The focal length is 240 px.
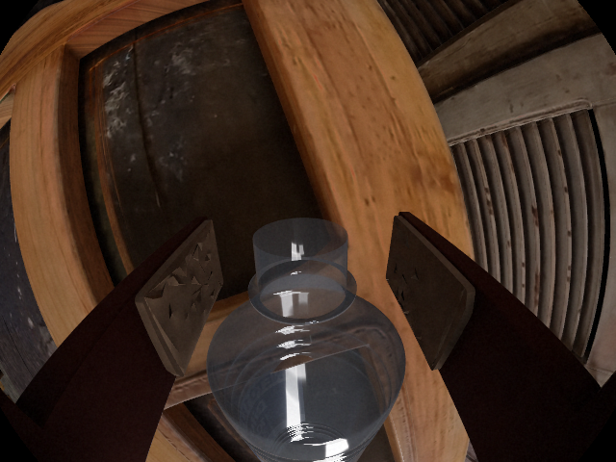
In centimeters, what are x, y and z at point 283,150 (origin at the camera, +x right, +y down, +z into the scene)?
(-1.9, -6.1, 17.7)

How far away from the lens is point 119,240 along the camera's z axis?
6.21 inches

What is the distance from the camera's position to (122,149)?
15.2 cm

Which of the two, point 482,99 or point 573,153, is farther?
point 482,99

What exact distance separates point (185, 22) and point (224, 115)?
0.12 meters

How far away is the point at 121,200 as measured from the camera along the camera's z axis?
156 mm

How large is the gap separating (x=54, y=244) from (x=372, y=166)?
22.6 cm

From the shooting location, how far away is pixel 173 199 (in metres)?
0.17

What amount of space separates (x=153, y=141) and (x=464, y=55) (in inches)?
16.21

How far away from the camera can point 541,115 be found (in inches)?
7.02

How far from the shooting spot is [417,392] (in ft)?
0.54

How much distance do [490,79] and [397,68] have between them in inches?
8.65

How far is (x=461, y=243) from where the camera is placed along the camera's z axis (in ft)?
0.53

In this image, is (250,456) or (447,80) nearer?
(250,456)

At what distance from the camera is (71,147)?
0.391 feet

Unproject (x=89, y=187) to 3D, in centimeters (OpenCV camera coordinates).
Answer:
(-18.6, -3.7, 14.8)

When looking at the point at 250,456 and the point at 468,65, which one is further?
the point at 468,65
